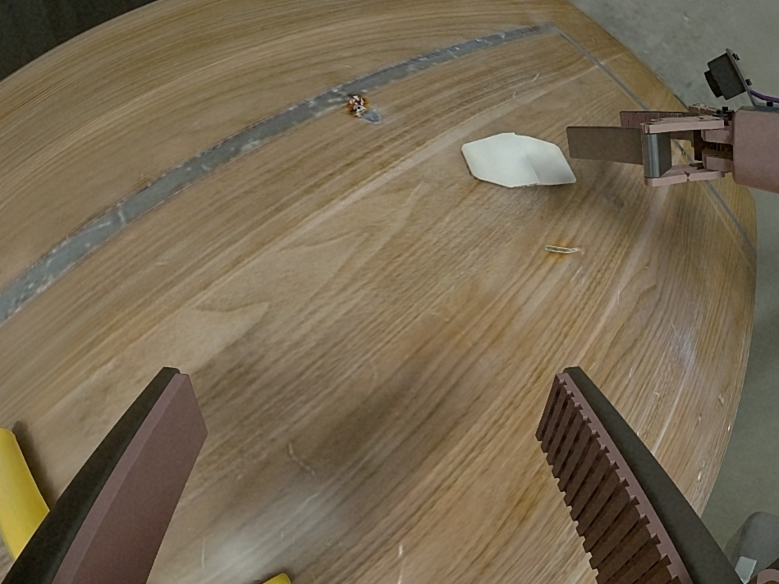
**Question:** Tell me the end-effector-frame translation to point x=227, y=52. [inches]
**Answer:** Using the gripper's own axes, the move from the fingertips to point x=227, y=52 is 4.8 inches left, 5.2 inches up and 9.5 inches forward.

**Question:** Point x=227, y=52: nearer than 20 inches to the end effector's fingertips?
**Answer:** Yes.

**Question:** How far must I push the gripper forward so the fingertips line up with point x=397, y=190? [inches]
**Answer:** Point x=397, y=190: 6.5 inches.

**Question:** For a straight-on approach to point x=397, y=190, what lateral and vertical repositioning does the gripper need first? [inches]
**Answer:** Approximately 0.7 inches right and 0.7 inches up.

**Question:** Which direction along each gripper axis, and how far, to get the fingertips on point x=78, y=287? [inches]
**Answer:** Go 6.5 inches left, 0.5 inches down and 3.1 inches forward.

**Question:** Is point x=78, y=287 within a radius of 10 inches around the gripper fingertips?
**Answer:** Yes.

